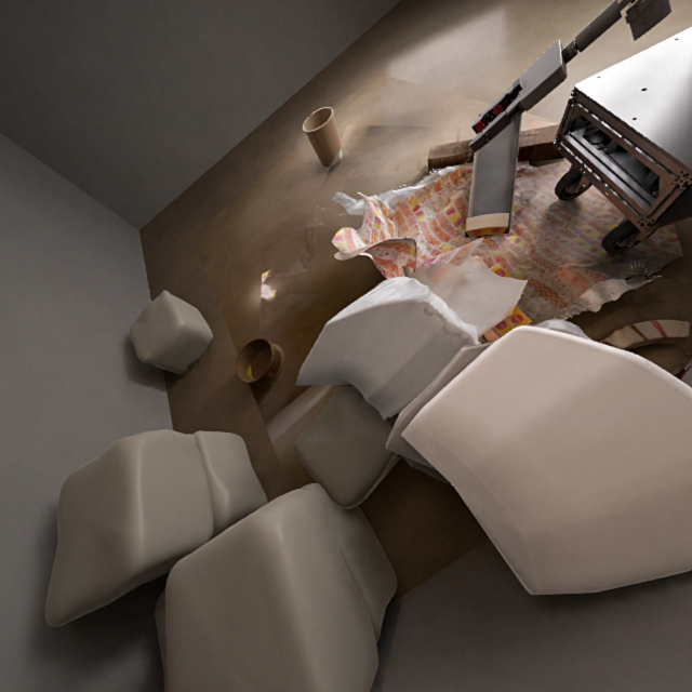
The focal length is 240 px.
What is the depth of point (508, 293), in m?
0.844
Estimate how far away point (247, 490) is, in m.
1.002
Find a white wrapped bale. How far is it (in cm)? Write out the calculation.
Pixel: (615, 478)
Opposite edges: (492, 541), (665, 370)
Size in the image = √((665 − 492)² + (541 − 370)²) = 243 px
Physical size ≈ 37.2 cm
Distance from the camera = focal length × physical size ÷ size in the image = 240 × 37.2 ÷ 243 = 36.7 cm
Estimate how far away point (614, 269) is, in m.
0.898
